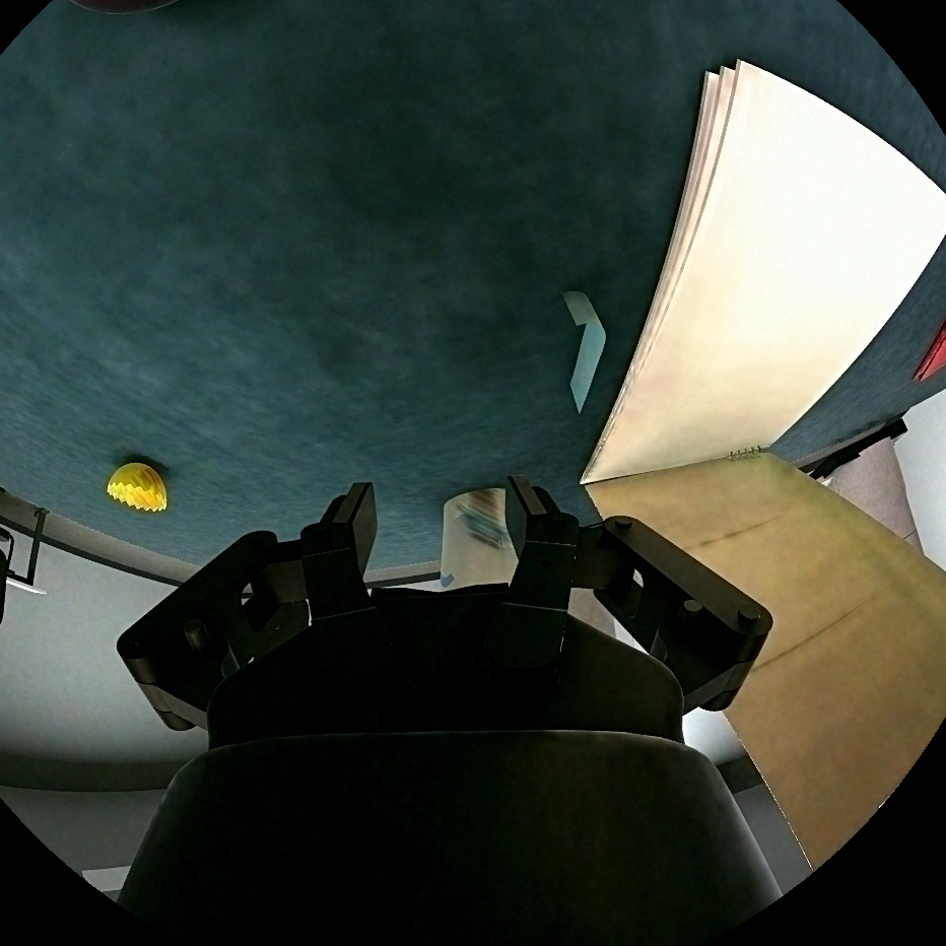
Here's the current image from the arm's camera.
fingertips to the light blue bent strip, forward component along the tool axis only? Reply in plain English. Looking down the gripper's axis, the fingertips are behind the light blue bent strip by 0.018 meters.
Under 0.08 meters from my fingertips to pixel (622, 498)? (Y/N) N.
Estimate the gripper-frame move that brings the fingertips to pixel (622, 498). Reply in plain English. Measured from the fingertips in the gripper's frame, pixel (622, 498) lies 0.140 meters to the right, 0.055 meters down and 0.118 meters forward.
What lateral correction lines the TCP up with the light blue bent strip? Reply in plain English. Seen from the wrist camera, the light blue bent strip is offset from the fingertips by 0.065 meters to the right.
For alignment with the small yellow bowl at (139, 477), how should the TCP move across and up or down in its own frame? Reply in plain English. To center the small yellow bowl at (139, 477) on the tool axis, the gripper moves 0.200 meters to the left and 0.017 meters down.
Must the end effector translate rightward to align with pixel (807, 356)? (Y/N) Y.
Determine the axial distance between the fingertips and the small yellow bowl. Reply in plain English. The gripper's remaining advance to be level with the small yellow bowl is 0.060 meters.
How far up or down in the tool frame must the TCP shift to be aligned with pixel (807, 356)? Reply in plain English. The up/down move of the end effector in its own frame that lines it up with pixel (807, 356) is 0.067 meters up.
